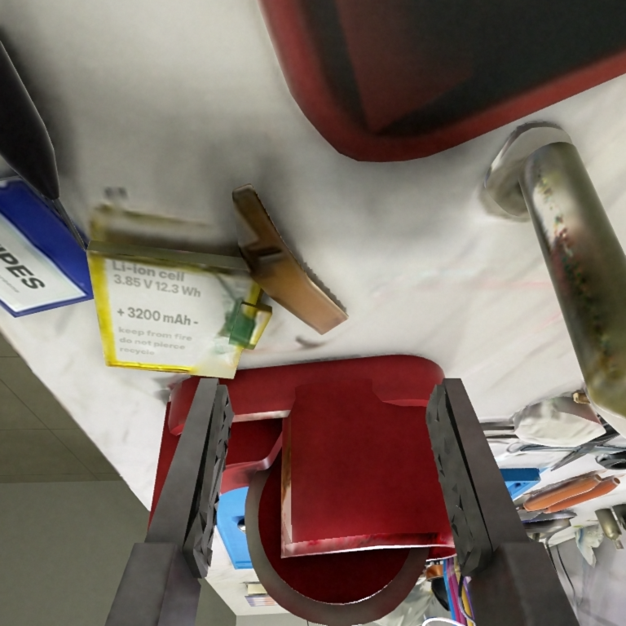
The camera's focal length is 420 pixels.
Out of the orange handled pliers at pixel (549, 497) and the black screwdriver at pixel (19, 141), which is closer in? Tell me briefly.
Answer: The black screwdriver is nearer.
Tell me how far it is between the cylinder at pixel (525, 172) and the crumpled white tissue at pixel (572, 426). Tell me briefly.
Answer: Around 7.9 in, point to point.
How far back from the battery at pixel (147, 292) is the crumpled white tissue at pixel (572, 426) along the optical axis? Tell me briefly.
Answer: Just about 4.0 in.
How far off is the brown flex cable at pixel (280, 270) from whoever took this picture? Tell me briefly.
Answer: Estimated at 6.2 in.
